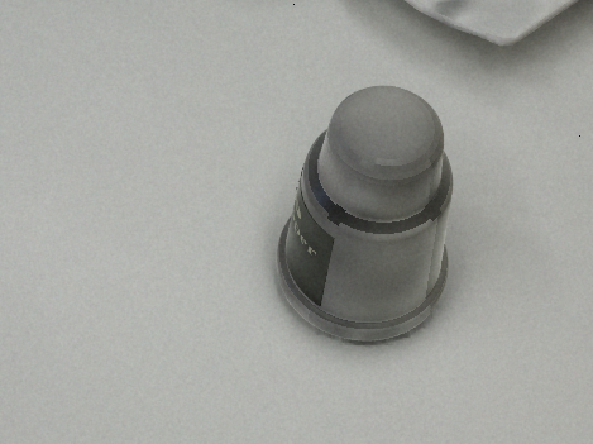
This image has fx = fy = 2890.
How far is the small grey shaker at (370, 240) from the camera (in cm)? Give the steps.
Physical size ~ 4.5 cm
Opposite edges: (285, 224), (447, 255)
Apparent size = sqrt((447 - 285)**2 + (255 - 224)**2) = 165 px
Depth = focal length * physical size / apparent size = 2890 * 4.5 / 165 = 78.8 cm
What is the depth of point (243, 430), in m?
0.741
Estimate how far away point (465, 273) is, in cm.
77.2
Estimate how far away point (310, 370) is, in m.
0.752
